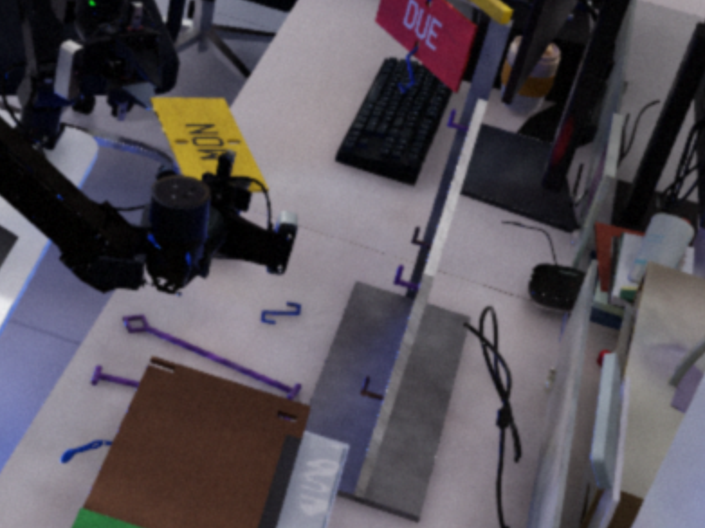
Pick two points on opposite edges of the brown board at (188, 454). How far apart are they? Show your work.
True size: about 19.0 cm
Edge pixels: (117, 431), (288, 487)
Apparent size = sqrt((288 - 117)^2 + (487 - 431)^2) = 180 px
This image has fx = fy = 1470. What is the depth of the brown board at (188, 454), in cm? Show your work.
Depth = focal length * true size / apparent size = 1470 * 19.0 / 180 = 155.2 cm
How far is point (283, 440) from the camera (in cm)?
160.3
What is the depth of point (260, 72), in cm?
250.8
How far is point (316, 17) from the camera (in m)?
2.719
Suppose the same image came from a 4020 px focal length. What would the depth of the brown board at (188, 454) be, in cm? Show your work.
Depth = focal length * true size / apparent size = 4020 * 19.0 / 180 = 424.3 cm
